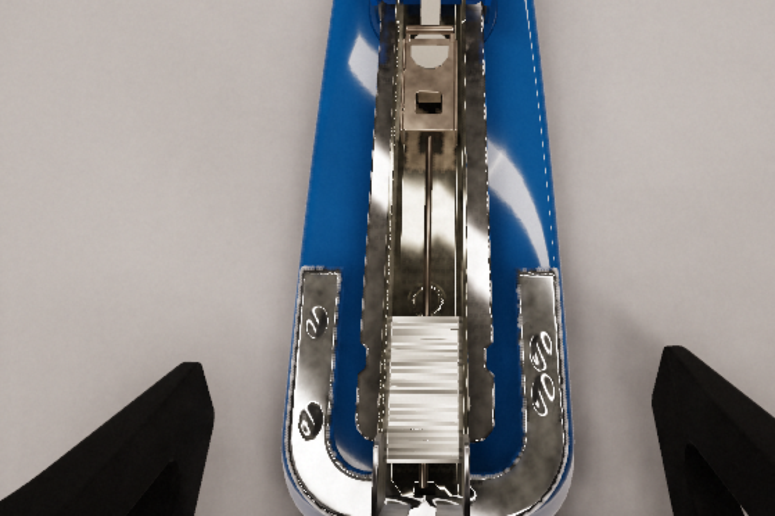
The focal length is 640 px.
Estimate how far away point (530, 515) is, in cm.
12.2
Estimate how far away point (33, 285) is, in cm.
14.7
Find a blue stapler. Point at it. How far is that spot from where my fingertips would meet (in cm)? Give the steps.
Where the fingertips would meet: at (431, 380), depth ≈ 10.9 cm
Blue stapler: at (405, 146), depth ≈ 13.2 cm
Forward = object depth - fingertip depth = 13.2 - 10.9 = 2.3 cm
Right of the fingertips ≈ -0.6 cm
Down from the fingertips ≈ -4.1 cm
Distance = √(forward² + right² + down²) = √(2.3² + (-0.6)² + (-4.1)²) = 4.7 cm
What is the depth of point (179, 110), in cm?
16.0
